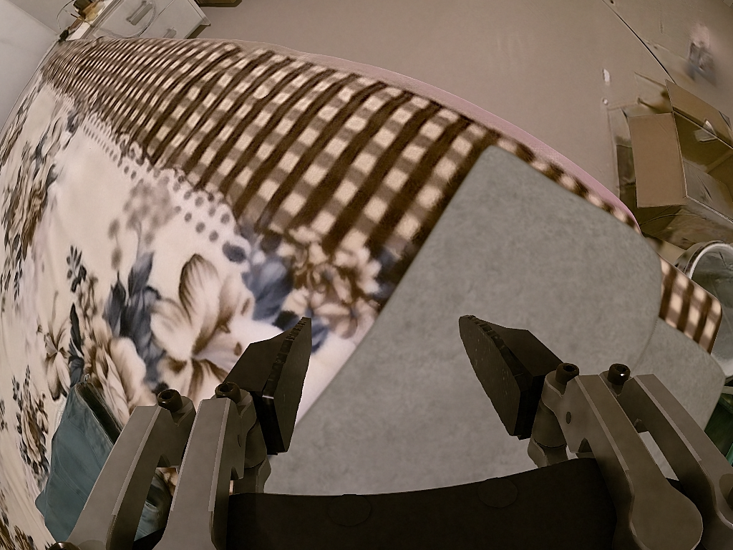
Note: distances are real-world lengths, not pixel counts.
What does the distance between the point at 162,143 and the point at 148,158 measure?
24 mm

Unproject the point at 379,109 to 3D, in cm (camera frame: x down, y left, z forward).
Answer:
(-15.1, -1.1, 28.0)

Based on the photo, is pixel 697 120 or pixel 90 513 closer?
pixel 90 513

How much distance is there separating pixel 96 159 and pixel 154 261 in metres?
0.24

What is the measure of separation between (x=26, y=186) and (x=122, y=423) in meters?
0.60

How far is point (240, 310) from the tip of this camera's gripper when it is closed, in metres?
0.17

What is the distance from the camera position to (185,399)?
0.06m

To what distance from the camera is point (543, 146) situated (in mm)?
264

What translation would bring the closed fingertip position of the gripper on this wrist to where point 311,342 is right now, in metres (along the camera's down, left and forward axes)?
(0.006, 0.028, -0.009)

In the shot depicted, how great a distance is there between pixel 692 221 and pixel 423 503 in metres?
0.93

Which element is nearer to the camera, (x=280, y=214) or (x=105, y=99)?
(x=280, y=214)

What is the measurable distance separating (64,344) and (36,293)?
132mm

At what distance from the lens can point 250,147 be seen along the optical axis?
29.1 centimetres

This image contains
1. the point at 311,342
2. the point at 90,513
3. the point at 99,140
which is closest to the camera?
the point at 90,513

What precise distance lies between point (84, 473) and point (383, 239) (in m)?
0.43

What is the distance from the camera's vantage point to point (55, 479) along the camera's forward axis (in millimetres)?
243

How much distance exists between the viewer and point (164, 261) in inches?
11.29

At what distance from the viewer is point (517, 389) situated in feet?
0.23

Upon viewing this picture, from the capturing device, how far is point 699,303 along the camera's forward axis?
8.80 inches

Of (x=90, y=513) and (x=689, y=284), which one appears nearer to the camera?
(x=90, y=513)

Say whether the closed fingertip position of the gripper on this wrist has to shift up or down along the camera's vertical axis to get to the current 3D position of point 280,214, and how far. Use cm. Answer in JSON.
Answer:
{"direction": "up", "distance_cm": 7.0}

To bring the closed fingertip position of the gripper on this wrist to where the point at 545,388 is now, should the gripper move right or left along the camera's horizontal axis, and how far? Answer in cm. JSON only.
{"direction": "right", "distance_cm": 3.2}

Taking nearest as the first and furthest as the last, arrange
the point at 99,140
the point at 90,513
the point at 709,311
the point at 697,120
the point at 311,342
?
the point at 90,513
the point at 311,342
the point at 709,311
the point at 99,140
the point at 697,120

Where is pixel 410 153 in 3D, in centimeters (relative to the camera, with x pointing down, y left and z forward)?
(-10.2, -3.7, 26.7)

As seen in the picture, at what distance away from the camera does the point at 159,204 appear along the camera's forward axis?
302 mm

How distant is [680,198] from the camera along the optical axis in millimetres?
483

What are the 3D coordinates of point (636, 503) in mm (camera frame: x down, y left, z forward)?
(26, -31, 23)
